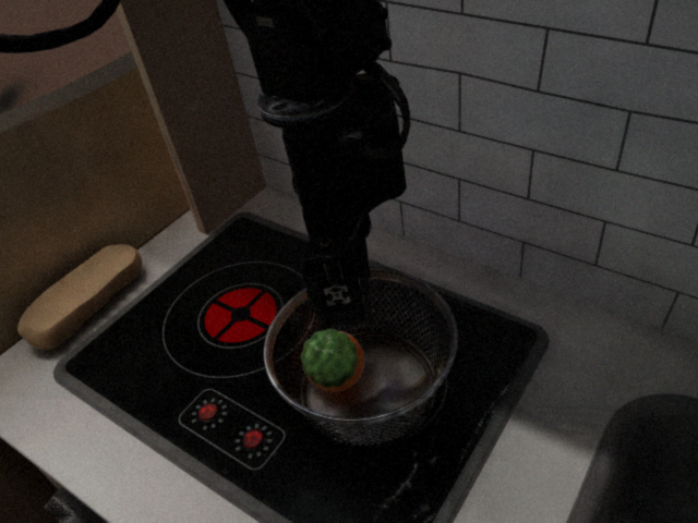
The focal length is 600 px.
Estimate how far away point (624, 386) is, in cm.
36.6
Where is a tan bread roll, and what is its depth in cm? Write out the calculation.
Location: (109, 265)
Endpoints: (26, 341), (131, 246)
Span in pixels = √((131 - 26)² + (341 - 246)²) = 142 px
Actual span ≈ 9.7 cm
Depth = focal length × actual span / span in pixels = 600 × 9.7 / 142 = 41.0 cm
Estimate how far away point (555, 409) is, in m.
0.358
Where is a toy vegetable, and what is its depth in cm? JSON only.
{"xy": [329, 348], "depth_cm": 33.2}
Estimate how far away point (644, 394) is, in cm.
36.0
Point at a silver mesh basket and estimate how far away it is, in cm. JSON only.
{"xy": [390, 387], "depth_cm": 37.0}
